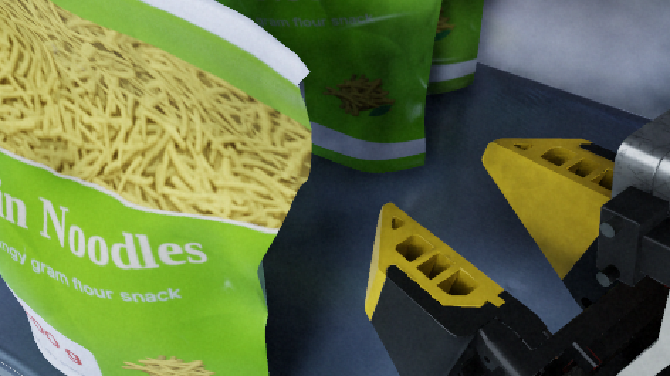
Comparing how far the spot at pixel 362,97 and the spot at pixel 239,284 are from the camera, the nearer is the spot at pixel 239,284.
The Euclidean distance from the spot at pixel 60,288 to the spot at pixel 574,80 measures 44.4 centimetres.
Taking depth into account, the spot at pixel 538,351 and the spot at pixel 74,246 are 19.0 centimetres apart.
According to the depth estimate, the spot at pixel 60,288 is 30.7 centimetres from the camera.
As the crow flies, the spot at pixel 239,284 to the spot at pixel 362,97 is 19.3 centimetres.
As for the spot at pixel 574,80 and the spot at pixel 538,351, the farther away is the spot at pixel 574,80.
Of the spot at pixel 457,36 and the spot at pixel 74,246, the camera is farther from the spot at pixel 457,36.
